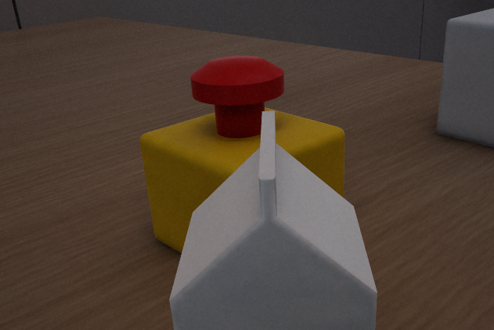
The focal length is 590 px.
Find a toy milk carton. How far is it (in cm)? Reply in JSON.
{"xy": [280, 233], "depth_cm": 11.1}
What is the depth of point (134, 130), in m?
0.45
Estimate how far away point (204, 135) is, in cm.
26.0
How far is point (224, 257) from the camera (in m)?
0.11
